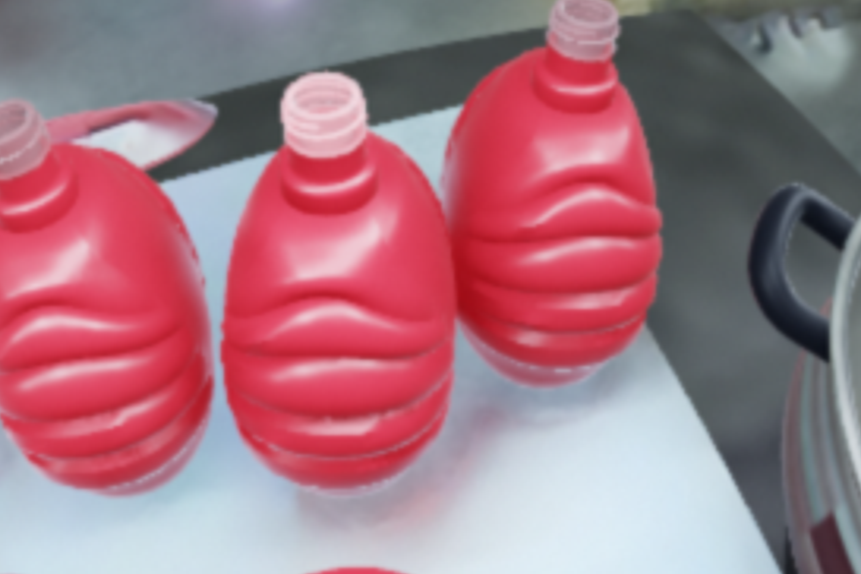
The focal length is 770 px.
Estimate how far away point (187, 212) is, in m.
0.401
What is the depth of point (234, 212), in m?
0.400
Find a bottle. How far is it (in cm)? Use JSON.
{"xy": [361, 244], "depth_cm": 22.3}
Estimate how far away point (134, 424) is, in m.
0.244
